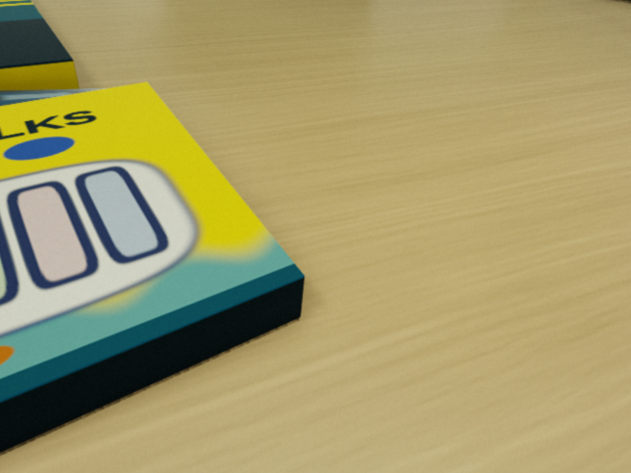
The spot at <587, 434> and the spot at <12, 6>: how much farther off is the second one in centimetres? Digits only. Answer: 14.6
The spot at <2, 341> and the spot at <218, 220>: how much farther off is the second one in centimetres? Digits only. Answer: 4.0
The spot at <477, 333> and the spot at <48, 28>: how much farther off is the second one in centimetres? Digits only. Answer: 10.3
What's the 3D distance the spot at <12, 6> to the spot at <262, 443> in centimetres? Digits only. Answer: 27.6
